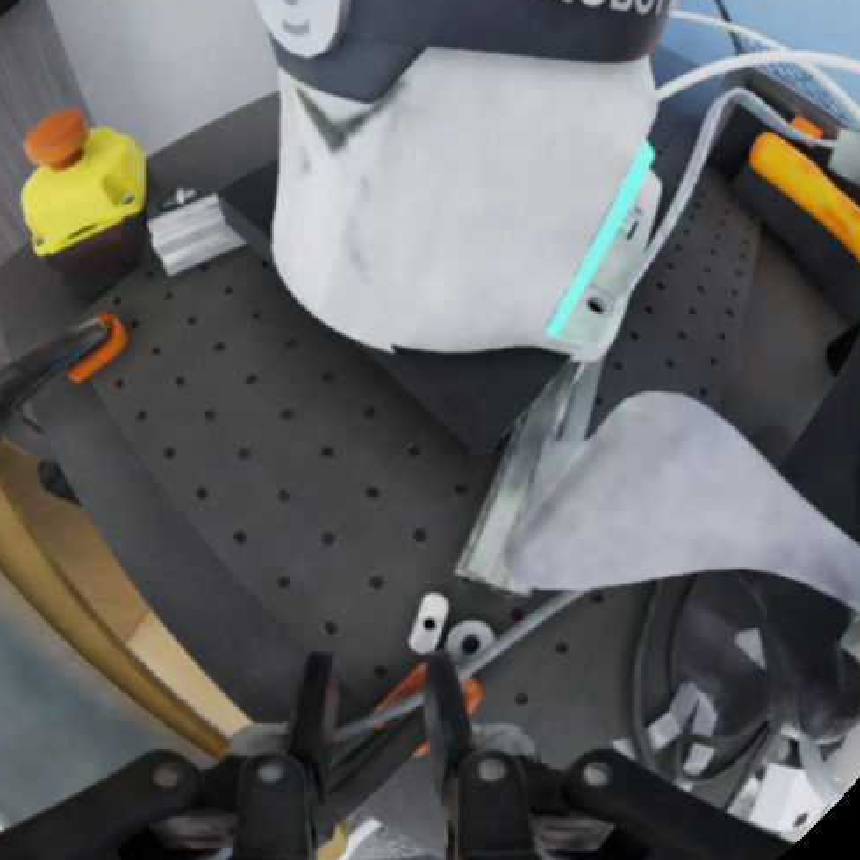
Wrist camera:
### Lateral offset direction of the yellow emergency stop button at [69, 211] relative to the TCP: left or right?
Left

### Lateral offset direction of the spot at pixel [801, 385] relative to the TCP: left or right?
Right

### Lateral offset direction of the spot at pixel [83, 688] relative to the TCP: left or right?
Left

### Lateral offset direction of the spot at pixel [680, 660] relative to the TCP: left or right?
Right

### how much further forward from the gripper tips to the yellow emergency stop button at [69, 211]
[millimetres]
97 millimetres

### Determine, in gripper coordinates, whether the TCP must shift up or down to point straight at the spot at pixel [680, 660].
Down

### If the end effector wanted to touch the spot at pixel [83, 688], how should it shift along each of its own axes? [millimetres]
Left: 159 millimetres, down: 92 millimetres and forward: 53 millimetres

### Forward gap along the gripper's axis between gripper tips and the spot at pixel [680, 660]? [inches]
1.3 inches

